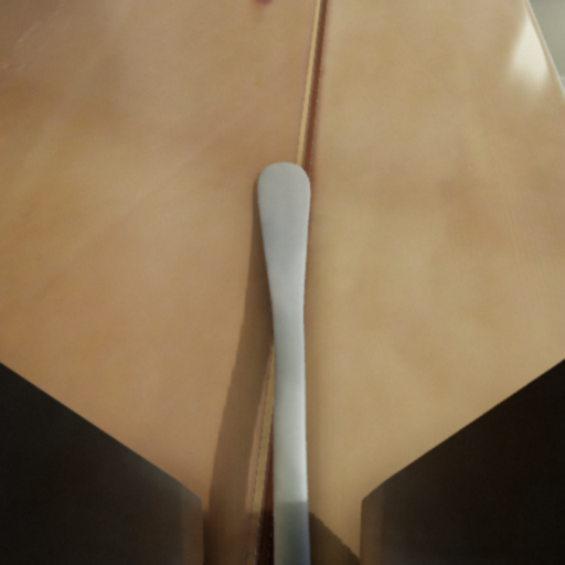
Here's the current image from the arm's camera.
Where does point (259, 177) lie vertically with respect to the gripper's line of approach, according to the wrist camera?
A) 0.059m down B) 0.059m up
B
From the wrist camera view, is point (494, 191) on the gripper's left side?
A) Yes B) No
B
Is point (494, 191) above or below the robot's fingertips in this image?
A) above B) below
A
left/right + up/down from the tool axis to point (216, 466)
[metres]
0.012m to the left, 0.004m up
